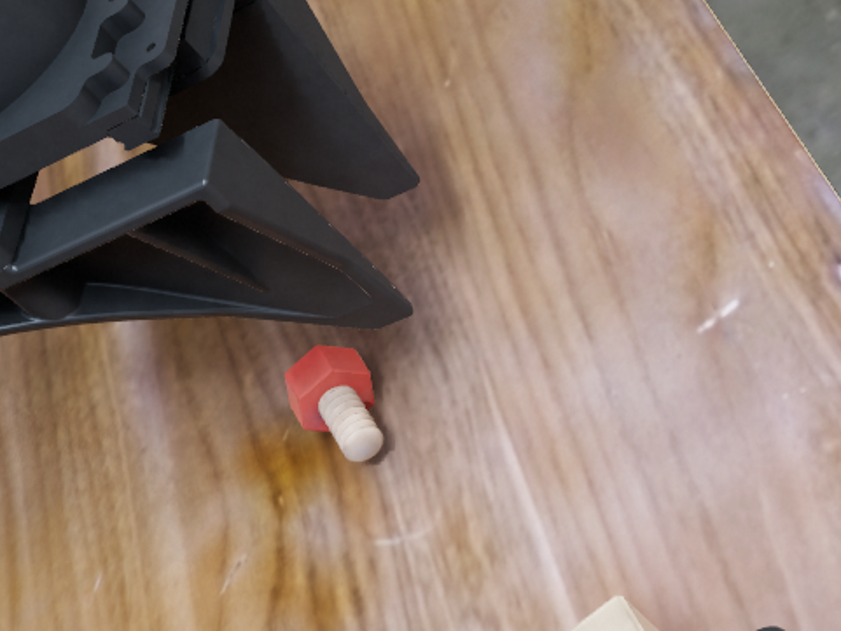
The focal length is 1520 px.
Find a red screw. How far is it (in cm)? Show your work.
Pixel: (324, 376)
Opposite edges: (294, 412), (373, 396)
Size in the image = sqrt((373 - 294)**2 + (412 - 396)**2) = 81 px
Physical size ~ 2.3 cm
Distance = focal length * physical size / size in the image = 1520 * 2.3 / 81 = 43.2 cm
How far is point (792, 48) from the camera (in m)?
1.057
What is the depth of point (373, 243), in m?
0.482
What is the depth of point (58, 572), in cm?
46.8
